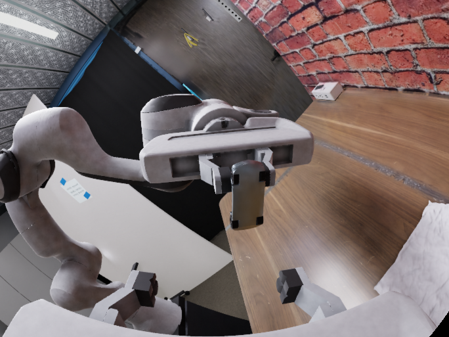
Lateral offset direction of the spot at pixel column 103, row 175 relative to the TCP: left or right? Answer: left
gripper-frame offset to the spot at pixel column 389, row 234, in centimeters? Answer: right by 33.4 cm; down by 10.5 cm; forward by 11.5 cm
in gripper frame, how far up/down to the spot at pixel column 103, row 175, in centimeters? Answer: down by 2.2 cm
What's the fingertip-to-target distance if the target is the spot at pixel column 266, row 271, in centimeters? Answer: ~41.9 cm
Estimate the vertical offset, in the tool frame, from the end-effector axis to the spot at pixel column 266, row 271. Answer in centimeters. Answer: down by 29.1 cm
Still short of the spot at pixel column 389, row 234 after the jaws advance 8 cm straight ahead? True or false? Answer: true
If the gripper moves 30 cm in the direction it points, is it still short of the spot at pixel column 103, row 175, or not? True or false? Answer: false
